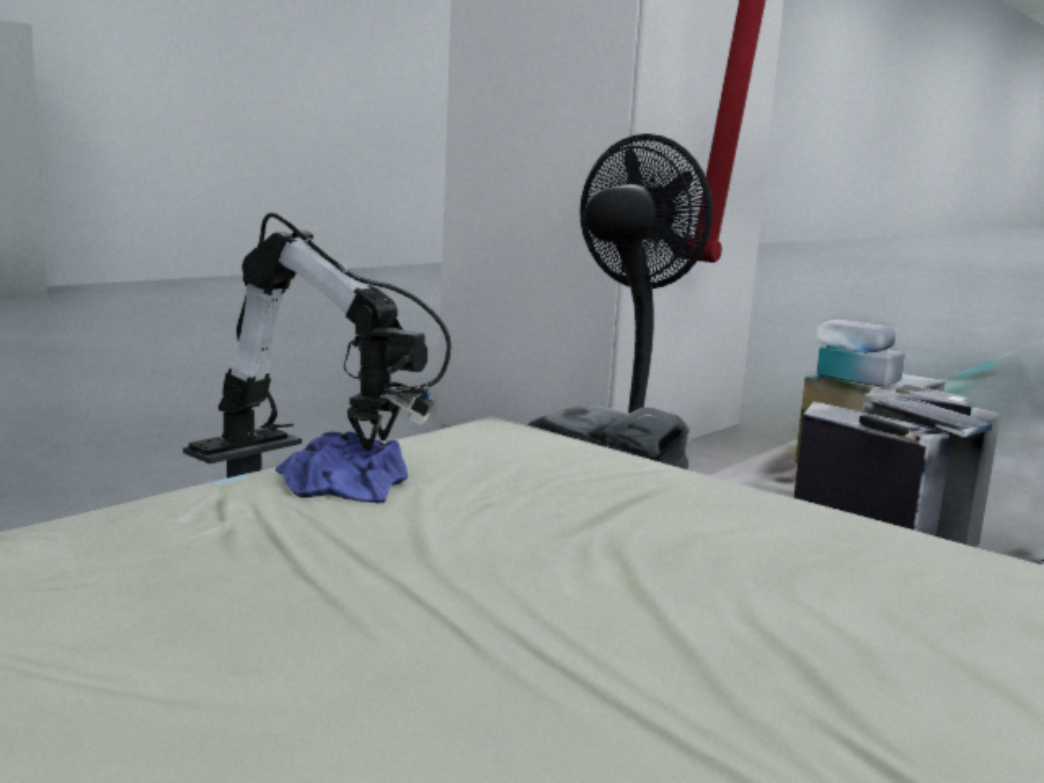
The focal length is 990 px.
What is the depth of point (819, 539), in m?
1.71
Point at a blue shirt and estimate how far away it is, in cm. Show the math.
Pixel: (379, 472)
Endpoints: (284, 460), (407, 471)
Size in pixels = √((407 − 284)² + (471 − 460)²) = 123 px
Real size ≈ 23.3 cm
Distance = focal length × real size ÷ size in pixels = 990 × 23.3 ÷ 123 = 187.5 cm
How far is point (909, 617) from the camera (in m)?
1.42
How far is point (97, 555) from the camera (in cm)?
148.0
